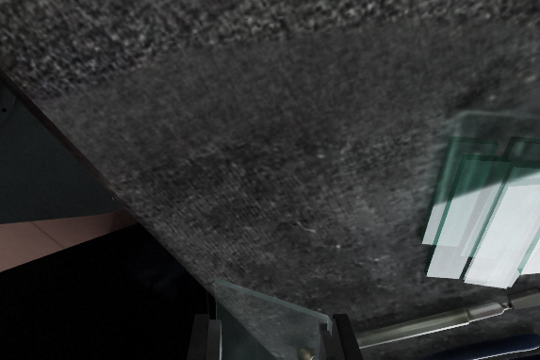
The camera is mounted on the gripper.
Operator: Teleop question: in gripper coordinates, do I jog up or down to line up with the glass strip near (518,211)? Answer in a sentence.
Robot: Move the gripper down.
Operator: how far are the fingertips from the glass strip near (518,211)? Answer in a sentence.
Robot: That's about 200 mm.
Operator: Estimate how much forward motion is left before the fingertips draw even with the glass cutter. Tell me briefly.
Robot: Around 175 mm forward.
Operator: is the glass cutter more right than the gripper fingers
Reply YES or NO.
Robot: YES.
